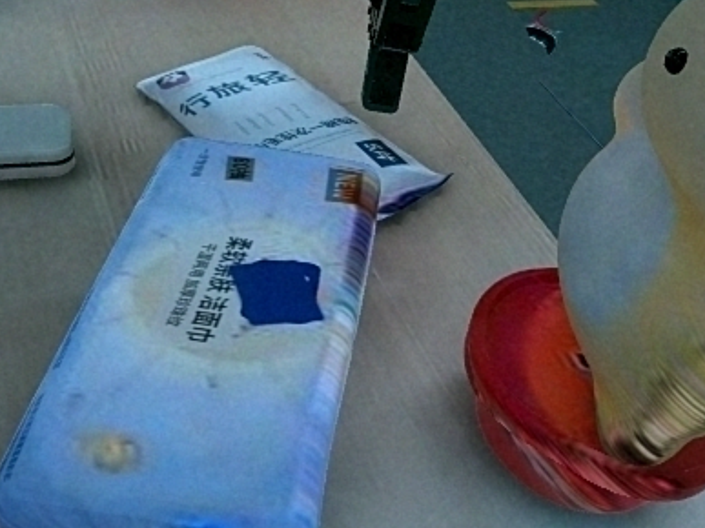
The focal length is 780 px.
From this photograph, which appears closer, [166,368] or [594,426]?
[166,368]

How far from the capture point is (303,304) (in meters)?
0.291

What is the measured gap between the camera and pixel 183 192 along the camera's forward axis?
1.090 ft

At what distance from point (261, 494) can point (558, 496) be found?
5.83 inches

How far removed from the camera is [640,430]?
0.922ft

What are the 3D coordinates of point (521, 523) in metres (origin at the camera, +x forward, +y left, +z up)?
(0.332, -0.073, -0.111)

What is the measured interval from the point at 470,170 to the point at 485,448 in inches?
8.33

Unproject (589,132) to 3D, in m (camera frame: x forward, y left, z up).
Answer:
(1.974, -0.617, 0.343)

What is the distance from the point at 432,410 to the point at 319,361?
11.1 cm

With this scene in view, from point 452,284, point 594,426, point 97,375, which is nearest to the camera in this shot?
point 97,375

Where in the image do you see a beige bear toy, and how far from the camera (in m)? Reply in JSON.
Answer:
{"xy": [704, 317], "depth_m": 0.244}

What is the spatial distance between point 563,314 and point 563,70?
199.8 centimetres

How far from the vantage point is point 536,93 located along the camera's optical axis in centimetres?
207.1

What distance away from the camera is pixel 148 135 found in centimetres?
48.3

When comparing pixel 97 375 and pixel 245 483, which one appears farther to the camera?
pixel 97 375

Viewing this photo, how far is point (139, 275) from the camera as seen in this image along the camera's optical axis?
0.974 feet

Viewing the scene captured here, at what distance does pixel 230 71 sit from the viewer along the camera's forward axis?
0.515 metres

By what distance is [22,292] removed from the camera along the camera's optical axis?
38.6cm

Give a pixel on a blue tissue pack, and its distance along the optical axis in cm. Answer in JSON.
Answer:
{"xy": [234, 284], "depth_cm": 29.7}
